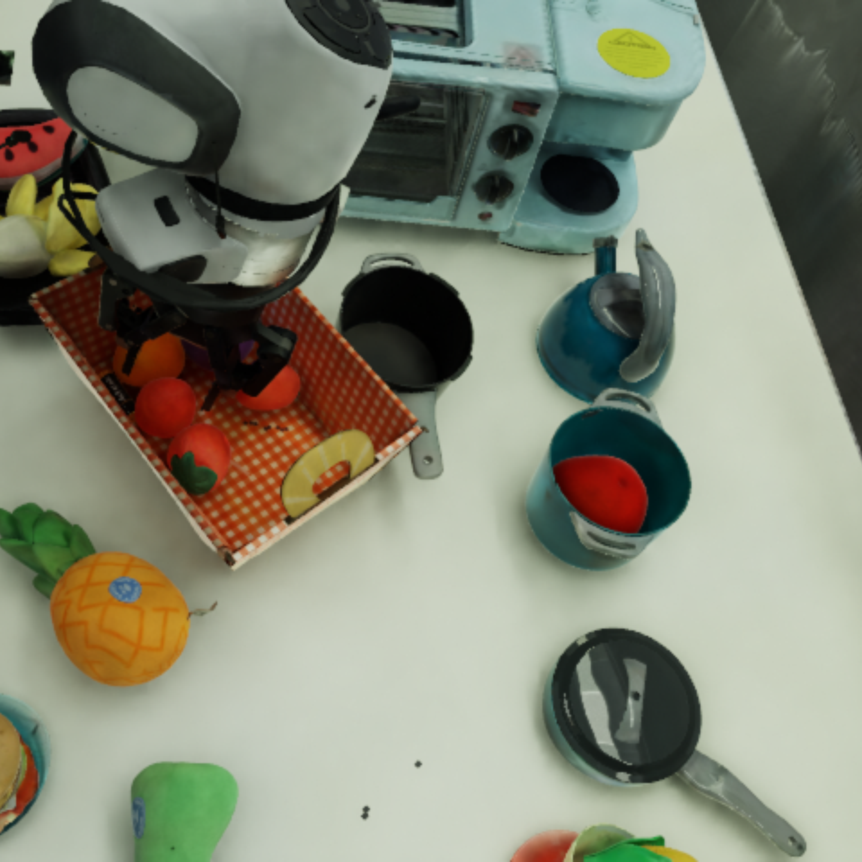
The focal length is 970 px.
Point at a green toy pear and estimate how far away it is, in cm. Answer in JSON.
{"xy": [164, 796], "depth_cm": 60.5}
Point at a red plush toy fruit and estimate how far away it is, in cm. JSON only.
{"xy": [171, 401], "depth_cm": 75.3}
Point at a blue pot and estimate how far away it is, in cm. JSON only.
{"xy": [654, 457], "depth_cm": 79.7}
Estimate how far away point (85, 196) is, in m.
0.62
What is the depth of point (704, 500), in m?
0.85
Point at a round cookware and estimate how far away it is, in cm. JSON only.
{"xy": [600, 695], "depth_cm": 70.3}
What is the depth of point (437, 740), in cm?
70.6
